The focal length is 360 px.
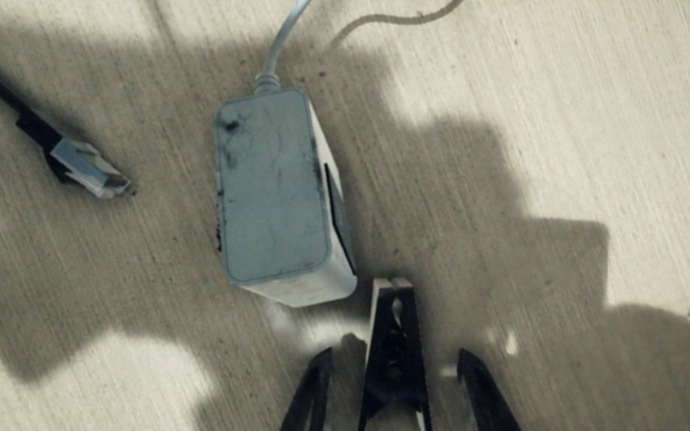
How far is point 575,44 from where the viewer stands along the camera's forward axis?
0.447ft

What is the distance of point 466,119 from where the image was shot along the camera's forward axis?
0.14m

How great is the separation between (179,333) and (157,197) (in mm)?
56

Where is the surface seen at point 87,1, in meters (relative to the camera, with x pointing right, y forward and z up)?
(-0.098, 0.160, 0.082)

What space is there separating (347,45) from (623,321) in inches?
6.15

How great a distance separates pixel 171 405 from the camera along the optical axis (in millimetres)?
149

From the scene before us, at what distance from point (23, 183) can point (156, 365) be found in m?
0.09

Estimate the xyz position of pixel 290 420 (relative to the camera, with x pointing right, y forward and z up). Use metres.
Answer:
(-0.015, 0.099, -0.059)

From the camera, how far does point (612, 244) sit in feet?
0.43

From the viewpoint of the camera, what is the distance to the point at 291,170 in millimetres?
97

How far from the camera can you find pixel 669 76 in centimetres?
13.1

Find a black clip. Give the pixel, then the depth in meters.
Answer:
(387,387), 0.119 meters

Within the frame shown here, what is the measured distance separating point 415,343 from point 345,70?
4.24 inches

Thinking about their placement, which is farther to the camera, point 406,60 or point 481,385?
point 406,60

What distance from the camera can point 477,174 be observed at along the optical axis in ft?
0.45

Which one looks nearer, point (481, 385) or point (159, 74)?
point (481, 385)

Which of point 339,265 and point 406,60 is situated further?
point 406,60

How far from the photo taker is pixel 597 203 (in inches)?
5.20

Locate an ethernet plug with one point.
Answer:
(57,155)
